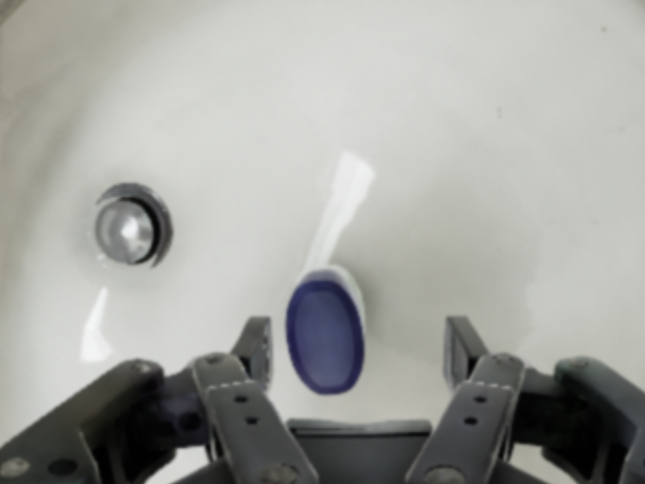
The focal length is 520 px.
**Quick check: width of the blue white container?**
The blue white container: about 3.5 cm.

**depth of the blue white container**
Roughly 22.9 cm from the viewpoint.

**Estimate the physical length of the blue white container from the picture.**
5.9 cm.

